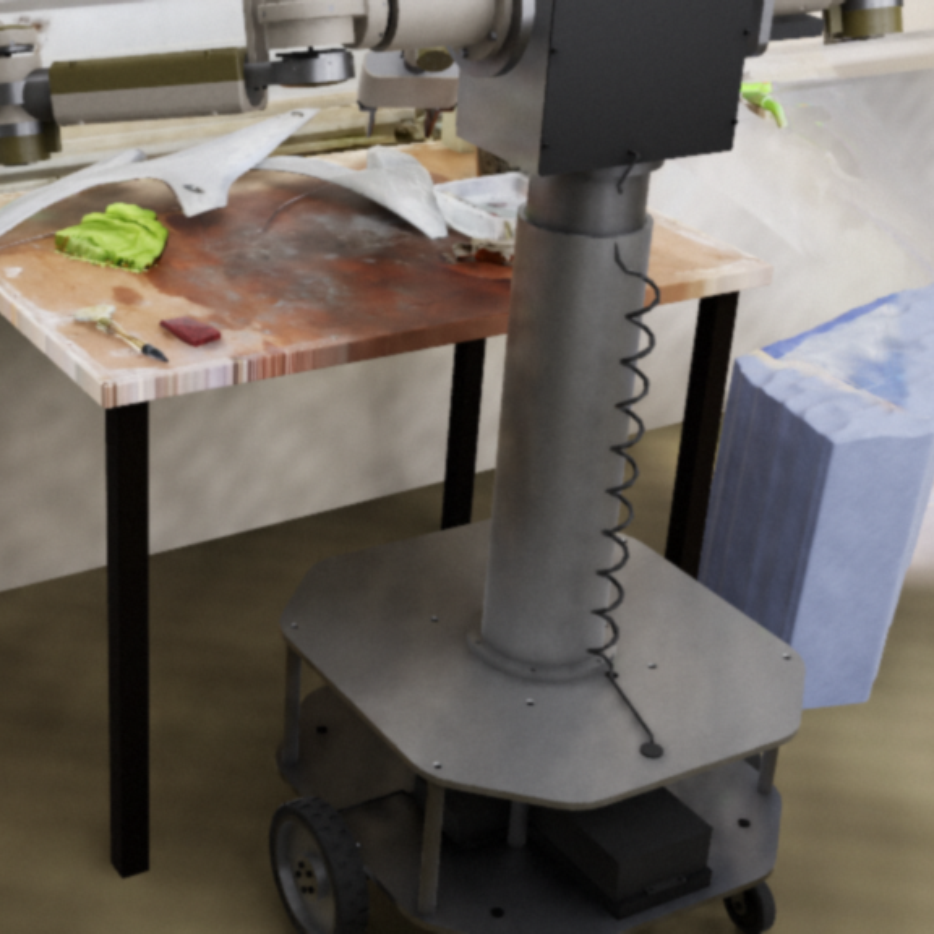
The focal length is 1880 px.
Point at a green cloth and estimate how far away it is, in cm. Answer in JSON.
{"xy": [132, 247], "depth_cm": 251.1}
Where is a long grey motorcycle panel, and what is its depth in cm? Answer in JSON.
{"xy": [197, 174], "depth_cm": 276.2}
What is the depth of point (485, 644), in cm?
237.3
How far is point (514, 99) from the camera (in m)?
2.002
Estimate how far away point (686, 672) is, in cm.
236.1
